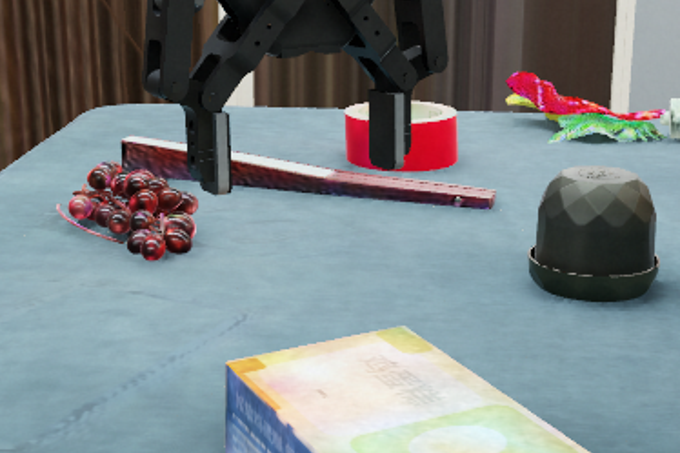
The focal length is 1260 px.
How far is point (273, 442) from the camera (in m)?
0.520
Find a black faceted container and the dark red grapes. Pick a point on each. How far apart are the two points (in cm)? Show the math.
Black faceted container: pixel (584, 241), depth ≈ 77.0 cm
Dark red grapes: pixel (155, 201), depth ≈ 89.7 cm
Difference in the image plane ≈ 27.7 cm
Depth difference = 89.7 - 77.0 = 12.7 cm
Straight-line distance = √(difference in the image plane² + depth difference²) = √(27.7² + 12.7²) = 30.5 cm
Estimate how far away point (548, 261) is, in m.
0.791
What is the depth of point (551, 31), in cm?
170.8
